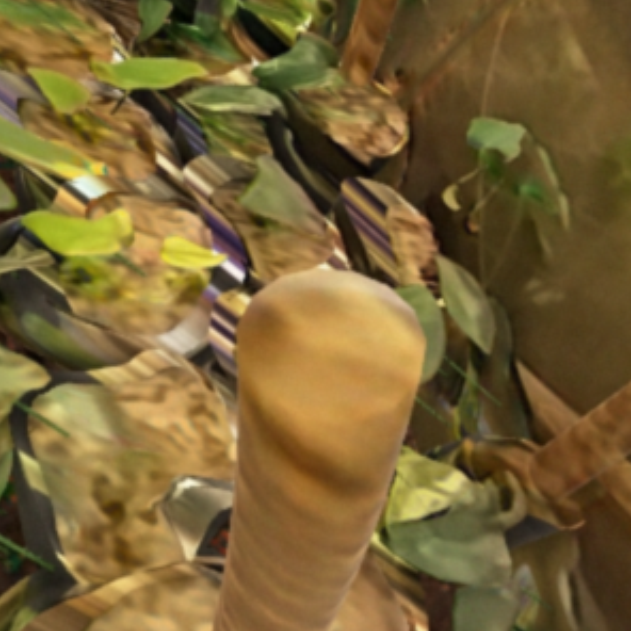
front-most of the spot at (103, 502), the spot at (393, 33): The spot at (103, 502).
front-most of the spot at (587, 212), the spot at (301, 47): The spot at (587, 212).
front-most of the spot at (9, 69), the spot at (18, 487): The spot at (18, 487).
true distance the spot at (9, 69) to the spot at (167, 301): 23.4 cm.
sensor-to-spot at (167, 301) distance: 42.6 cm.
